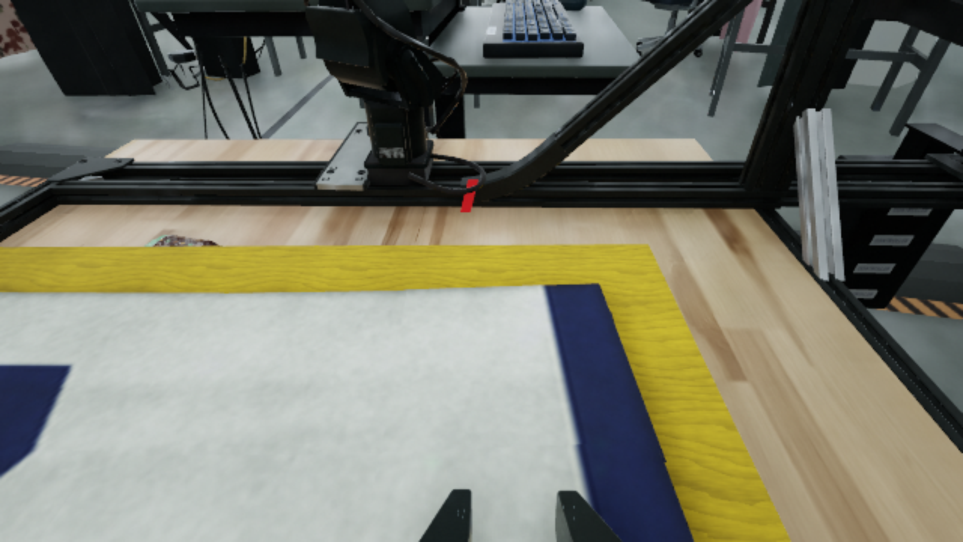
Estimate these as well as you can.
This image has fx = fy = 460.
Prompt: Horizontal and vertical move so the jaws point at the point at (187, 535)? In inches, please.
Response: Left by 3.1 inches and down by 0.7 inches.

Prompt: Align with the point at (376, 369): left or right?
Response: Left.

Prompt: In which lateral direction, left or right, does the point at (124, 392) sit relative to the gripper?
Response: Left.

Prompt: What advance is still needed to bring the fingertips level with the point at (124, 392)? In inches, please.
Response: 2.1 inches.

